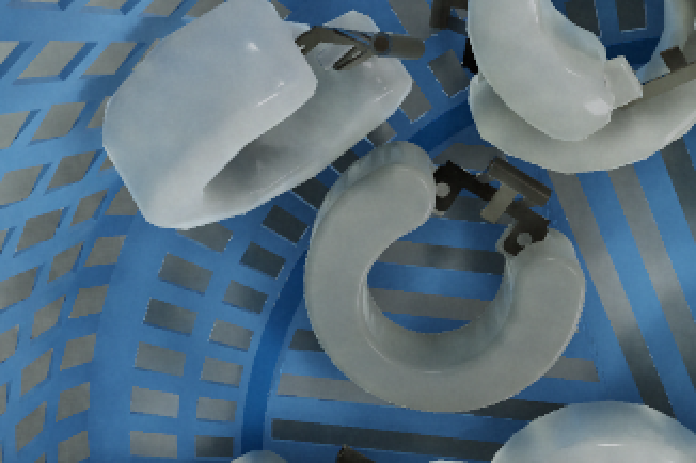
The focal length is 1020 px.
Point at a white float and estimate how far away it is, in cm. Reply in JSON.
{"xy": [455, 380], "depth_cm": 15.2}
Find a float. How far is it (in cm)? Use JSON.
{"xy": [581, 86], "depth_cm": 12.9}
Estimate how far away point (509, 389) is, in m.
0.152
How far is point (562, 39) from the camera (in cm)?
13.2
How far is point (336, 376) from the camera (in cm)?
16.7
